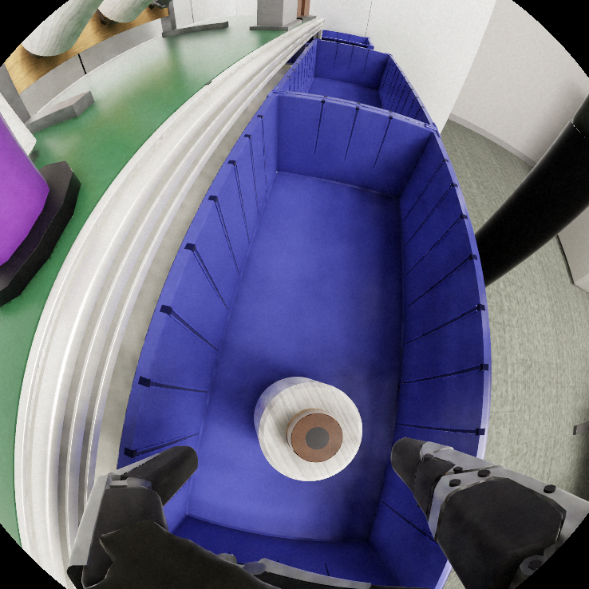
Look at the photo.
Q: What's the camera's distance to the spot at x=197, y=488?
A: Roughly 0.185 m.
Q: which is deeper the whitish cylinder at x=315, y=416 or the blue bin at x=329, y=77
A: The blue bin.
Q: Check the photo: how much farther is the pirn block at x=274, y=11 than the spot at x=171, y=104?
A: Roughly 0.101 m.
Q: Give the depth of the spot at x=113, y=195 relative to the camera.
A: Roughly 0.086 m.
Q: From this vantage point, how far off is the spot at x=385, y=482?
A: Roughly 0.195 m.
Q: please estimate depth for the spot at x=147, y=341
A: Roughly 0.122 m.
